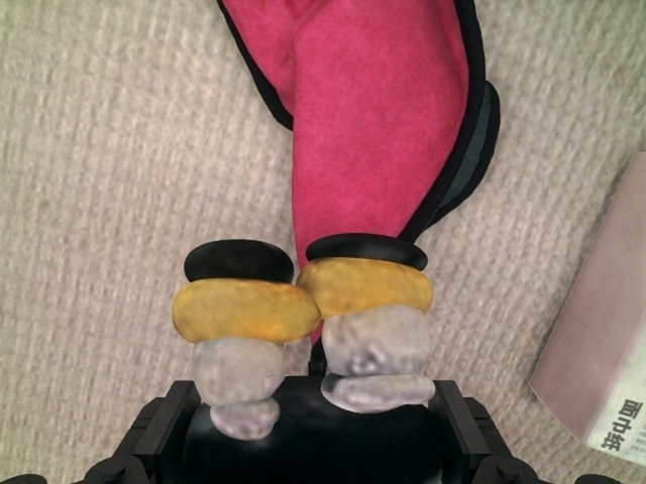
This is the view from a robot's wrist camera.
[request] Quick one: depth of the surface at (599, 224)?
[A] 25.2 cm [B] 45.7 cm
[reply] [A] 25.2 cm
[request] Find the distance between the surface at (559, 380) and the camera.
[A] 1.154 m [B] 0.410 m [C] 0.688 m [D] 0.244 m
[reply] [D] 0.244 m
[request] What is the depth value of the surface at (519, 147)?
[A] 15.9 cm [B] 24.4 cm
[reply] [B] 24.4 cm
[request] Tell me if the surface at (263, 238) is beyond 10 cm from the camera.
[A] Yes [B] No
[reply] [A] Yes
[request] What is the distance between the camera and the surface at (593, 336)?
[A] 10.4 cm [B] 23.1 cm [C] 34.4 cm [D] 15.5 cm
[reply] [B] 23.1 cm
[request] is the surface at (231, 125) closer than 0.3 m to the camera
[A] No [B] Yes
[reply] [B] Yes
